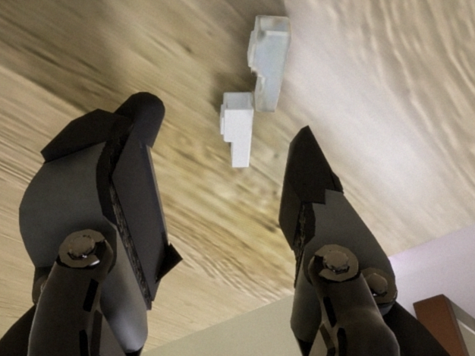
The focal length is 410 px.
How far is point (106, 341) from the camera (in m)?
0.077
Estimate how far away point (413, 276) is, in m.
1.743
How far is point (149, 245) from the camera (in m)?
0.116
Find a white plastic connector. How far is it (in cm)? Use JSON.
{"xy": [231, 123], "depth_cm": 13.0}
